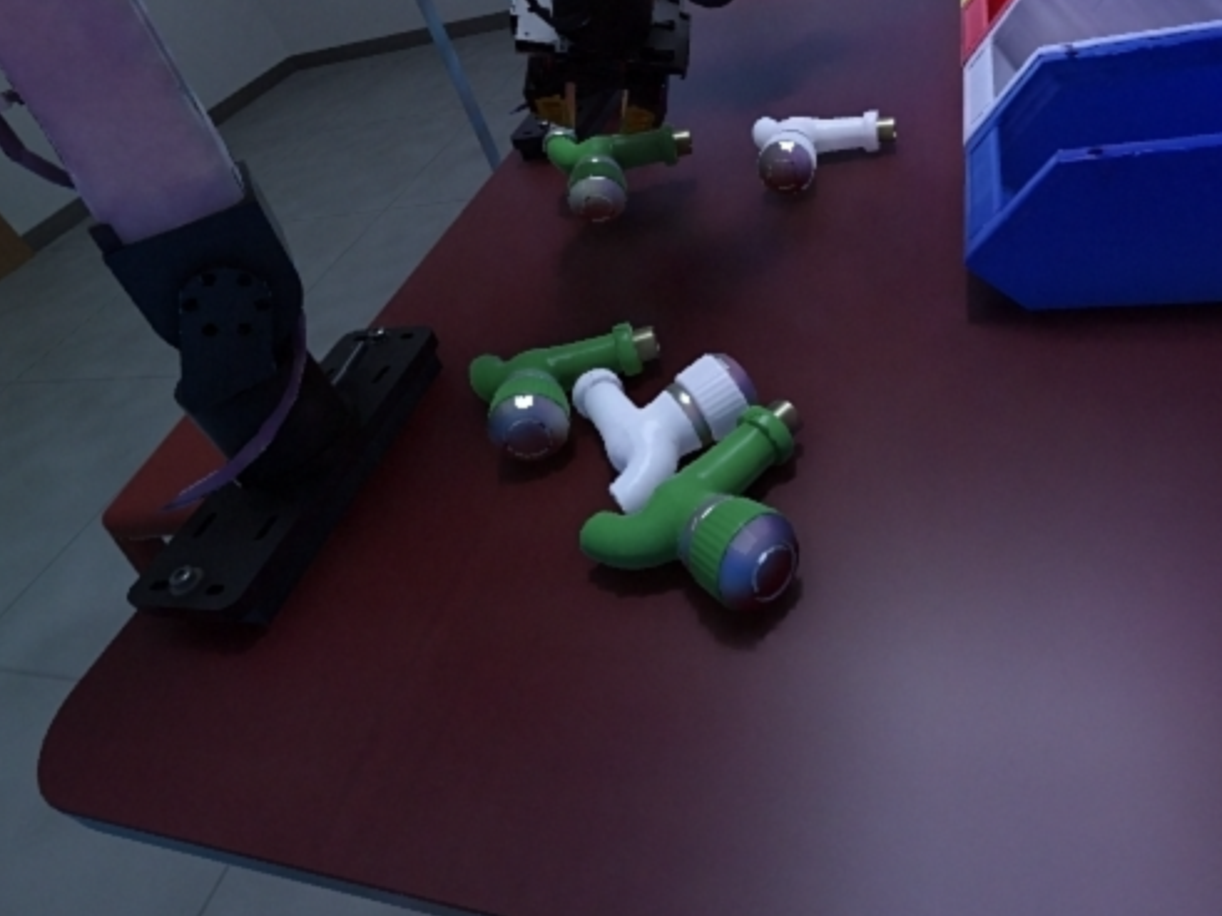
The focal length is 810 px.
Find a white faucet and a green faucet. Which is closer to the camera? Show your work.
White faucet: pixel (730, 389), depth ≈ 37.3 cm
Green faucet: pixel (730, 558), depth ≈ 29.6 cm
Comparison: 29.6 < 37.3
Answer: green faucet
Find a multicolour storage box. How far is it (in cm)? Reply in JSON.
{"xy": [1133, 108], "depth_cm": 43.7}
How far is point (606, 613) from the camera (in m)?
0.336
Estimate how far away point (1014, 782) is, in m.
0.250
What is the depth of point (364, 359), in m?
0.489
